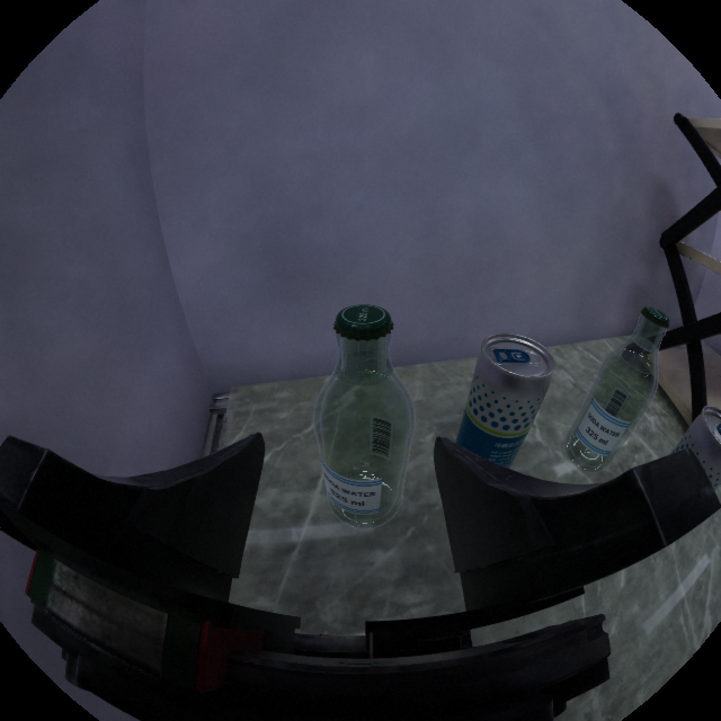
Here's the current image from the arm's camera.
Prompt: Tell me the distance from the camera to the point at [314, 89].
1: 7.9 inches
2: 14.8 inches
Response: 1

Prompt: Quick check: how far is the clear glass bottle near [355, 488] from the point at [346, 563]?
1: 2.9 inches
2: 1.9 inches
Response: 1

Prompt: For this image, determine the depth of the silver blue can near [508, 357].
1: 7.1 inches
2: 14.0 inches
3: 3.5 inches
4: 1.8 inches
Response: 1

Prompt: distance from the silver blue can near [508, 357] to the point at [471, 527]?
1: 4.8 inches
2: 3.3 inches
Response: 1

Prompt: Estimate depth: the point at [471, 527].
1: 0.7 inches
2: 1.2 inches
3: 3.4 inches
4: 2.0 inches
Response: 3

